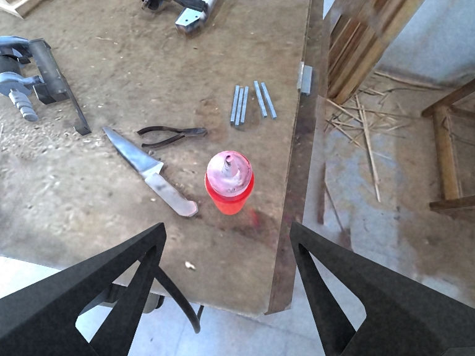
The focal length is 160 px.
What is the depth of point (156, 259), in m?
0.096
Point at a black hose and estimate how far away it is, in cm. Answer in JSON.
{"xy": [192, 315], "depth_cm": 26.1}
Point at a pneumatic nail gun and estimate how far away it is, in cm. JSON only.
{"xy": [23, 49], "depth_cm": 39.8}
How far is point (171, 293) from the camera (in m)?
0.231
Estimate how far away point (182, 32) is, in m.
0.449
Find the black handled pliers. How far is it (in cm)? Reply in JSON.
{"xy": [186, 133], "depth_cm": 35.8}
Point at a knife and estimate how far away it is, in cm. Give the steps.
Pixel: (173, 198)
Endpoints: (142, 177), (159, 161)
Size in the image = √((159 - 142)² + (177 - 161)²) = 23 px
Real size ≈ 4.7 cm
Depth = focal length · real size / size in the image = 160 · 4.7 / 23 = 32.7 cm
